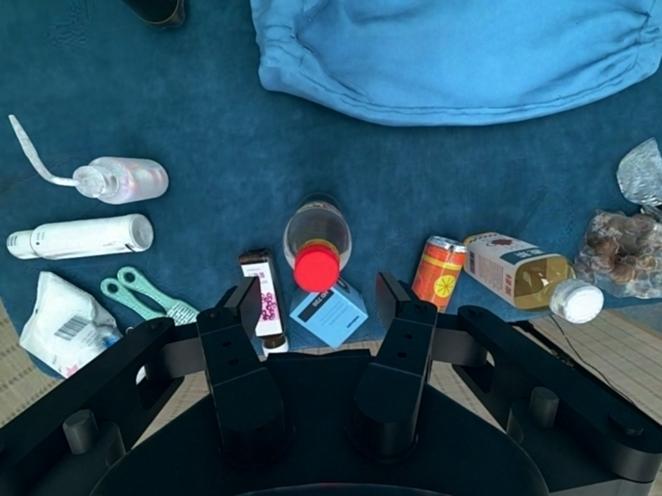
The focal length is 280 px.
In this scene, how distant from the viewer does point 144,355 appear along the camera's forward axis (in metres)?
0.085

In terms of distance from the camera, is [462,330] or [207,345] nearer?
[207,345]

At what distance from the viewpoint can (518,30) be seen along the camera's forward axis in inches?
13.94

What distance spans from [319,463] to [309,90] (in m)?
0.359

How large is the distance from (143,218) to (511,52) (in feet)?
1.757

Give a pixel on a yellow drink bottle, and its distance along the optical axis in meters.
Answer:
[519,274], 0.313 meters

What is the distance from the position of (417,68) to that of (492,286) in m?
0.296

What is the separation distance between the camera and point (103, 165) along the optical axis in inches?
11.95

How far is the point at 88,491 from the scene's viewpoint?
0.054 meters

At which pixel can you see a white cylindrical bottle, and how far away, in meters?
(139, 234), 0.385 meters

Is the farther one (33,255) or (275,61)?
(33,255)

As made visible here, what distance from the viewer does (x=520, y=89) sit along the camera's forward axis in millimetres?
375

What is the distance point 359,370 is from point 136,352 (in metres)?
0.066

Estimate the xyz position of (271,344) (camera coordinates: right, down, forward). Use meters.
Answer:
(-0.091, 0.148, 0.430)

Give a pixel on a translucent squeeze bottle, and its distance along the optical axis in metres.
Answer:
(139, 185), 0.326 metres

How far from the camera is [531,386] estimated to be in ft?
0.238

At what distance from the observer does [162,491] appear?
0.048m

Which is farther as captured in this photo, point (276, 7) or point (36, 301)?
point (36, 301)

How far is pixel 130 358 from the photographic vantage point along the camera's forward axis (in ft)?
0.266

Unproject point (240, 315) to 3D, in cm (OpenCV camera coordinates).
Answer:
(-3.6, 2.7, 11.4)
